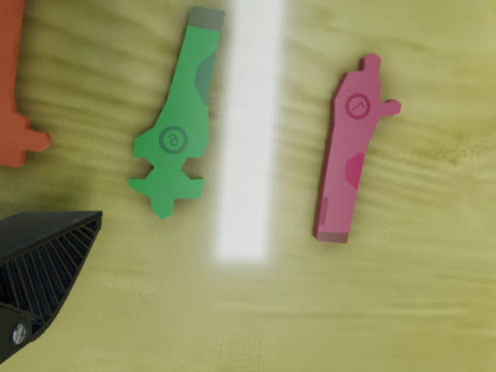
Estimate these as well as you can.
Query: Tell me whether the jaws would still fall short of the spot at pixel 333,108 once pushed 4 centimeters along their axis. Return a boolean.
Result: True
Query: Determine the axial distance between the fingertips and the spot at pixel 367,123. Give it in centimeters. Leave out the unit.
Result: 6.2
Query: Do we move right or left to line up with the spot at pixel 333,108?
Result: right
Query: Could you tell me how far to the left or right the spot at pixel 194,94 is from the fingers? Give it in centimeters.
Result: right 2.8
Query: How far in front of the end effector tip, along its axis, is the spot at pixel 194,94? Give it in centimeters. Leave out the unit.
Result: 3.8
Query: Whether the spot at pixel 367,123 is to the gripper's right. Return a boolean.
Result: True
